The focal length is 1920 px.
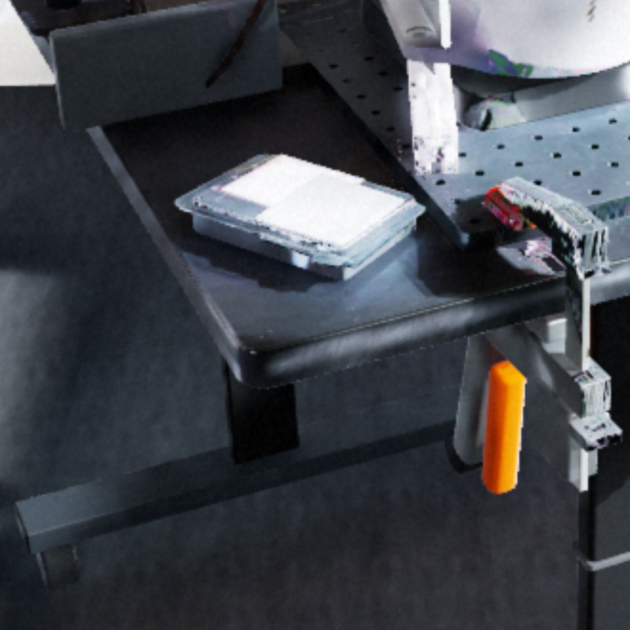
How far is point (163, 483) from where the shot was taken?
2265mm

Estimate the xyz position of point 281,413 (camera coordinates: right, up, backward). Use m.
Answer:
(-0.039, -0.115, -2.268)

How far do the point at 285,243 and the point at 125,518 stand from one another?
122.7 centimetres

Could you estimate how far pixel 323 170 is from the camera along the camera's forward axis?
3.664 ft

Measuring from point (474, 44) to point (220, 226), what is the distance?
0.655 ft

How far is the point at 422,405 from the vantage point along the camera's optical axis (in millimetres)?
2364

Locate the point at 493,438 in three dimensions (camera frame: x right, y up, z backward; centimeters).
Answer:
(11.0, -7.6, -118.5)

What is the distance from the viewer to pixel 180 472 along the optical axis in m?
2.28

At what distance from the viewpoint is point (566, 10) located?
1.13m

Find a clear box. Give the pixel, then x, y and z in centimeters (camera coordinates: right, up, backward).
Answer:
[249, 210], at (-3.7, 5.9, -108.2)

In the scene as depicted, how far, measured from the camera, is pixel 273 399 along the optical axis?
7.397ft

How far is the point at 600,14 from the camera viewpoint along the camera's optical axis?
44.95 inches

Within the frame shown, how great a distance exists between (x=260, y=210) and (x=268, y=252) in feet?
0.08

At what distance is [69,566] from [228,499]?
0.20 metres

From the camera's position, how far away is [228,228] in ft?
3.57
